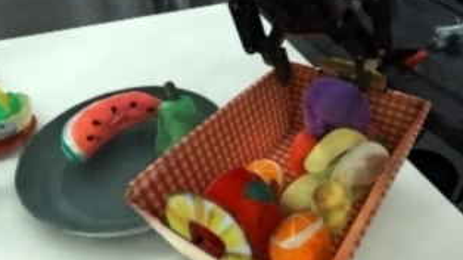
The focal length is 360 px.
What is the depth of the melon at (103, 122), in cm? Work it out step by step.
Real size ≈ 12.0 cm
Endpoints: (62, 149), (148, 94)
Apparent size = √((148 − 62)² + (149 − 94)²) = 102 px
Depth = focal length × real size / apparent size = 360 × 12.0 / 102 = 42.4 cm
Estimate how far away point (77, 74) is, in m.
0.628
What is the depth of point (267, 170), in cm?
37.8
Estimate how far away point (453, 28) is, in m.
0.550
